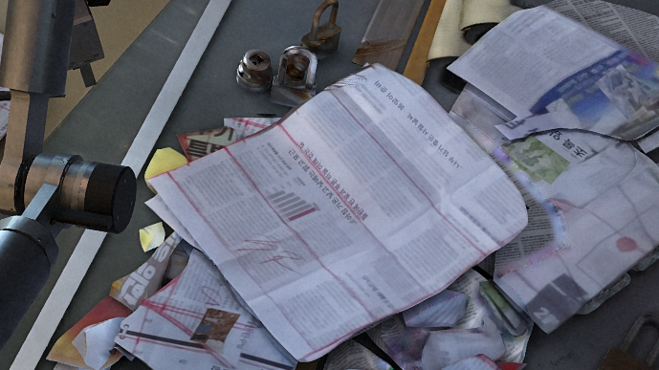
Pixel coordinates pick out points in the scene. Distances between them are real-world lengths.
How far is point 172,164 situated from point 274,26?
0.872 feet

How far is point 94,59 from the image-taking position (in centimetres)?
137.6

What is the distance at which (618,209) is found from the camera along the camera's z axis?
1564 millimetres

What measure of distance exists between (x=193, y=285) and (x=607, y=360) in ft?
1.53

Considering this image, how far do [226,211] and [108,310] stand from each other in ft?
0.57

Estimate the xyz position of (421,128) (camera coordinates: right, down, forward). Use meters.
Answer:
(0.109, -0.067, 1.570)

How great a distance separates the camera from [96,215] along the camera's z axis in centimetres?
118.9

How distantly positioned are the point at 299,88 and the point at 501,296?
36.1cm

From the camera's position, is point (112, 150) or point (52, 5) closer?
point (52, 5)

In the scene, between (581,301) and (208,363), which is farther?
(581,301)

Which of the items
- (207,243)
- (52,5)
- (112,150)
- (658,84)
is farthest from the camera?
(658,84)

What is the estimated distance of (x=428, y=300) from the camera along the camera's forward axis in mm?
1468

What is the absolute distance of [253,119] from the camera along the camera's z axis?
1618mm

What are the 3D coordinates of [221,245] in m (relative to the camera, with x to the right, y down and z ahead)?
(-0.119, 0.067, 1.469)

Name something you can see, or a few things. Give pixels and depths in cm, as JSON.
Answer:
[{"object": "newspaper scrap", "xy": [558, 272], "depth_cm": 149.6}, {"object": "long metal ruler", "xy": [56, 311], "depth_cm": 142.9}]

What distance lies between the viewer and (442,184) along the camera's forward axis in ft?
5.02

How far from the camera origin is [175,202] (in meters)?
1.51

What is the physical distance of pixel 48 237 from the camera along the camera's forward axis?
1.14 metres
